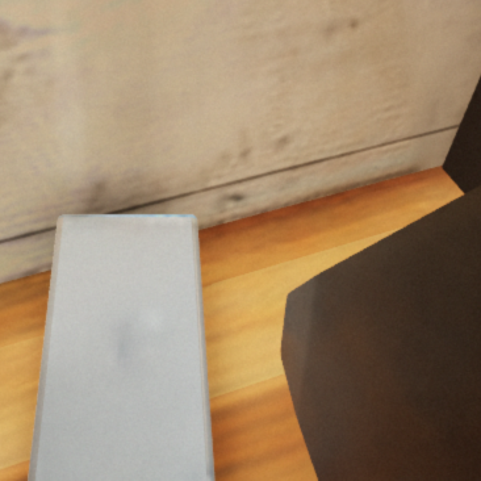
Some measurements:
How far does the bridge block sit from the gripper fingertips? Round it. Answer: 1 inch
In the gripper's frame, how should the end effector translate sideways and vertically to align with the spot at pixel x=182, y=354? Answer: Right: 1.0 cm, down: 1.6 cm
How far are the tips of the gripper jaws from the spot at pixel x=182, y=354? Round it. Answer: 1 inch
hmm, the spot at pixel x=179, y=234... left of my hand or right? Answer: Right
